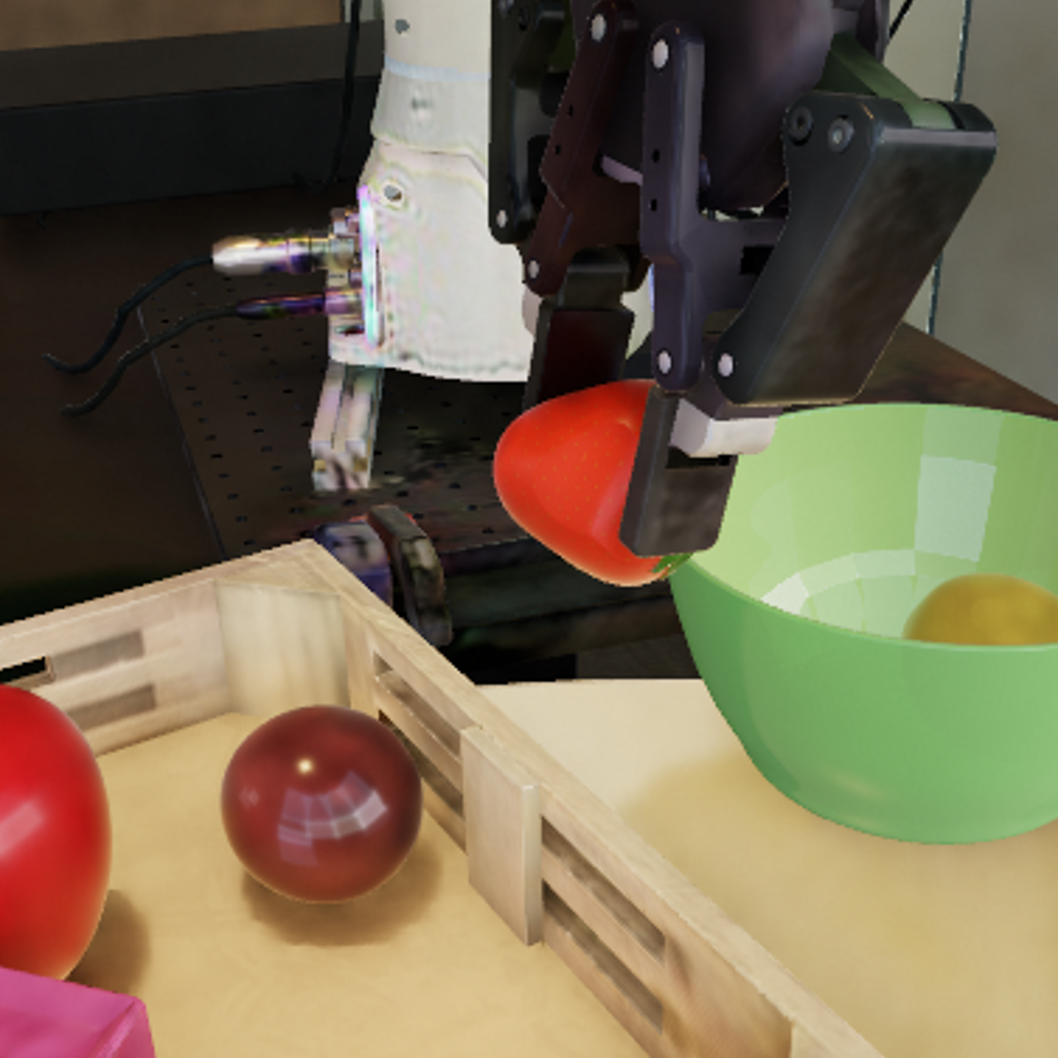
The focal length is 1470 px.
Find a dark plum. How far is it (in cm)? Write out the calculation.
Position in the image: (304, 787)
Edge pixels: (219, 804), (423, 804)
Size in pixels = 423 − 219 = 204 px
Real size ≈ 5.2 cm
Depth = focal length × real size / size in pixels = 1470 × 5.2 / 204 = 37.5 cm
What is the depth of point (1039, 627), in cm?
40.6
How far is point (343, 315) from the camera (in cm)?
77.5
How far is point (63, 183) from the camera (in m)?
1.244
